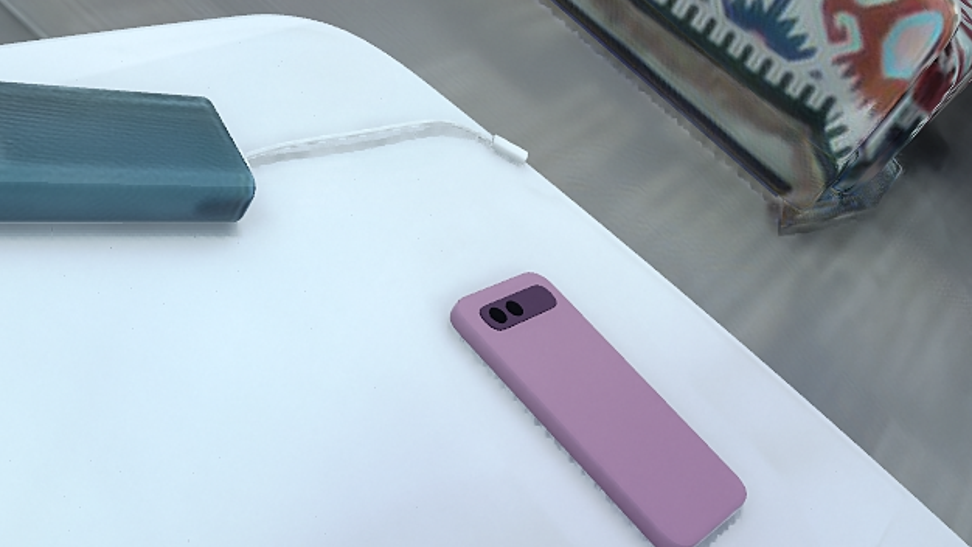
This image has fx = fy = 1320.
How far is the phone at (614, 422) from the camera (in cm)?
63.0
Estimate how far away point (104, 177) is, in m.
0.541
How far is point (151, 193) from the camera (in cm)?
55.6
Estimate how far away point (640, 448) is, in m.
0.623
